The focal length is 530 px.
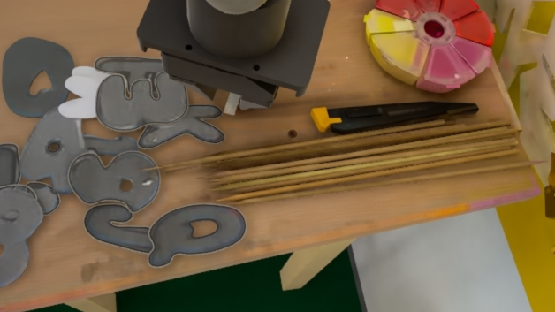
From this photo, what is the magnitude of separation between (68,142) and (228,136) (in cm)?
11.4

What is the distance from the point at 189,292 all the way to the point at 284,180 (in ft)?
2.442

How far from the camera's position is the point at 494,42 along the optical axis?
542 millimetres

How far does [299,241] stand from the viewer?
14.58 inches

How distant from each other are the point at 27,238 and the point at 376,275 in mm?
762

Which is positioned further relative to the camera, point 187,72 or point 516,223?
point 516,223

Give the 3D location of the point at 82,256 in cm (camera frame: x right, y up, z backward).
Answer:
(-12.9, -6.7, -35.0)

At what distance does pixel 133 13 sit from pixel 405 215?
265mm

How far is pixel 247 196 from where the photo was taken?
374mm

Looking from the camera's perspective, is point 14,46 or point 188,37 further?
point 14,46

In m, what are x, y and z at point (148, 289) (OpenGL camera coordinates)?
(-0.258, -0.266, -1.051)

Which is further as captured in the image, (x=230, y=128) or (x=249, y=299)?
(x=249, y=299)

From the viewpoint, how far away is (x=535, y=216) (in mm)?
515

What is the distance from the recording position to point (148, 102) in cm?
39.3

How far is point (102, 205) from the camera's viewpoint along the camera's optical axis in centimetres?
36.2

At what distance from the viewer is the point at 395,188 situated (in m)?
0.393

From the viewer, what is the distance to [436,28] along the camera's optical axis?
42.7cm
